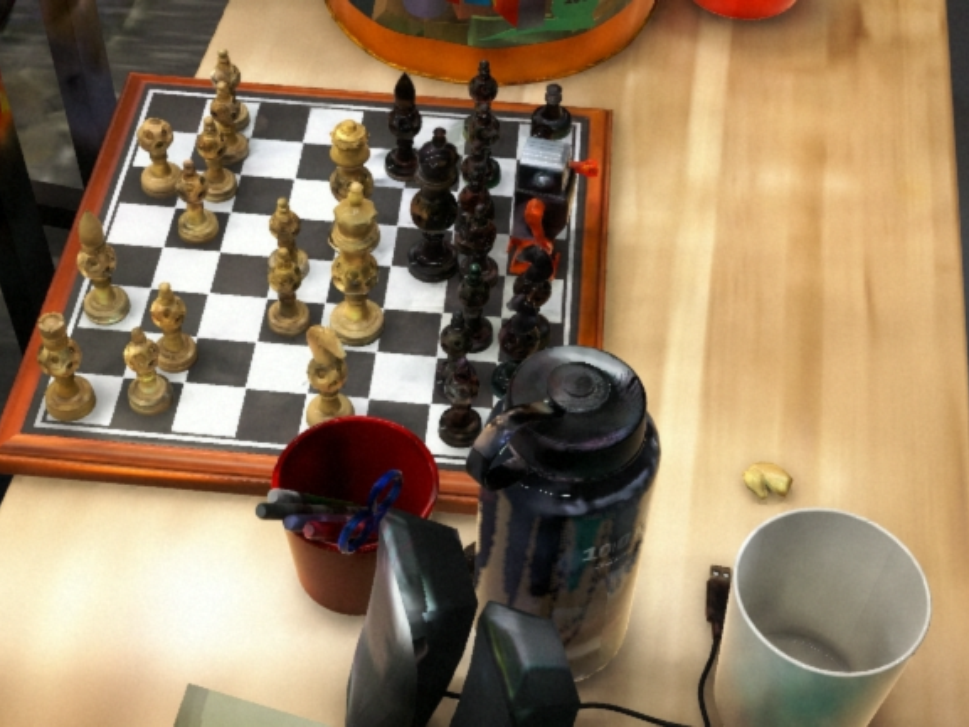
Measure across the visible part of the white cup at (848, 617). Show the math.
Physical size ≈ 10.2 cm
Opposite edges: (725, 617), (931, 617)
Size in the image = 931 - 725 = 206 px
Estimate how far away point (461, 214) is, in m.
1.064
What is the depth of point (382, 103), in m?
1.152
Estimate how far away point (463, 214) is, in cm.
106.3
